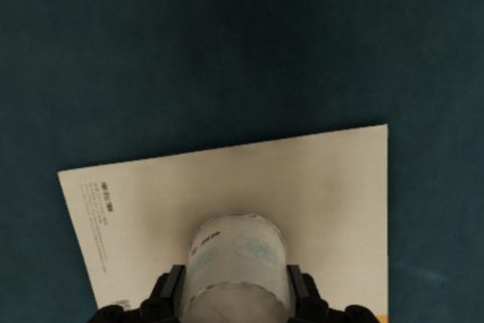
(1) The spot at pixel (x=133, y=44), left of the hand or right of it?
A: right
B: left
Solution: B
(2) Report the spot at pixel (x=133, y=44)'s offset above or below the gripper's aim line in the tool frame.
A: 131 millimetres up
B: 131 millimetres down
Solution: A
